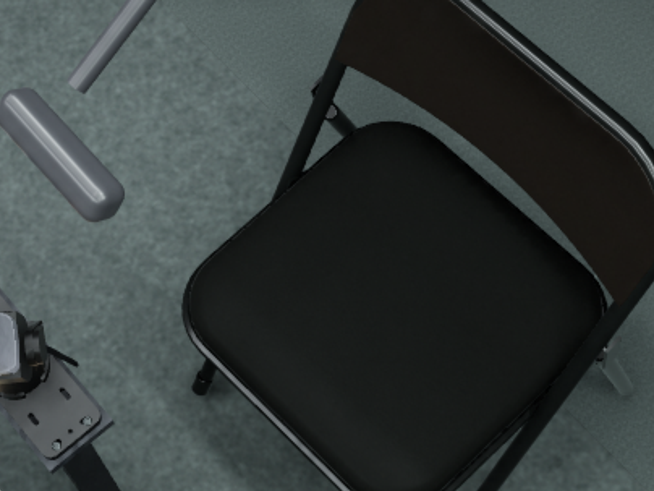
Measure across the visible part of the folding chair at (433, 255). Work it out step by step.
Actual size ≈ 50.0 cm
Endpoints: (268, 420), (595, 95)
Size in pixels = √((595 − 268)² + (420 − 95)²) = 461 px
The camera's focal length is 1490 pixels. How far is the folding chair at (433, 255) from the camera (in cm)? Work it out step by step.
Distance = focal length × actual size ÷ size in pixels = 1490 × 50.0 ÷ 461 = 161.6 cm
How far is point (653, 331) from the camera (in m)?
2.081
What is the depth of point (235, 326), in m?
1.678
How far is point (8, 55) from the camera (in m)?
2.308
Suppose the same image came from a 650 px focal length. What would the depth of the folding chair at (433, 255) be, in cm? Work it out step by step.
Distance = focal length × actual size ÷ size in pixels = 650 × 50.0 ÷ 461 = 70.5 cm
